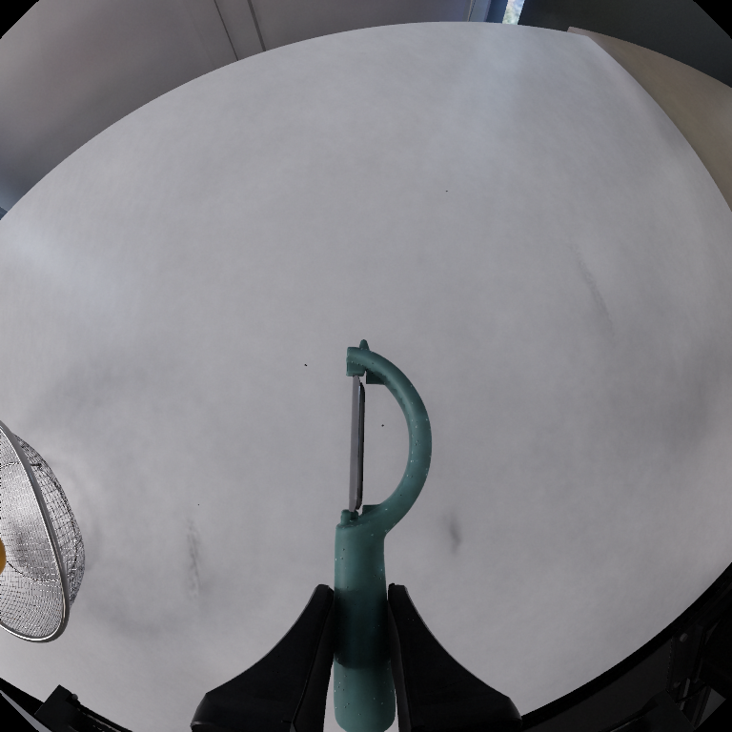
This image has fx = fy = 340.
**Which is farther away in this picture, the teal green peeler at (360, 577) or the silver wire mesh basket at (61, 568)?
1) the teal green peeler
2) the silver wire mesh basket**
2

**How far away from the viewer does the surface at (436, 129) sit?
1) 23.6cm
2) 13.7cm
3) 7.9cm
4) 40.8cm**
1

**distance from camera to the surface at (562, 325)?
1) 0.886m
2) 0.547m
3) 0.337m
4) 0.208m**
4

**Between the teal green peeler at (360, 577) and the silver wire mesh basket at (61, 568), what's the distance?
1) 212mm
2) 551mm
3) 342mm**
1

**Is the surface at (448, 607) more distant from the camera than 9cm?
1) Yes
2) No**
1

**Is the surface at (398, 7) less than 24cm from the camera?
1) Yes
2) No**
2

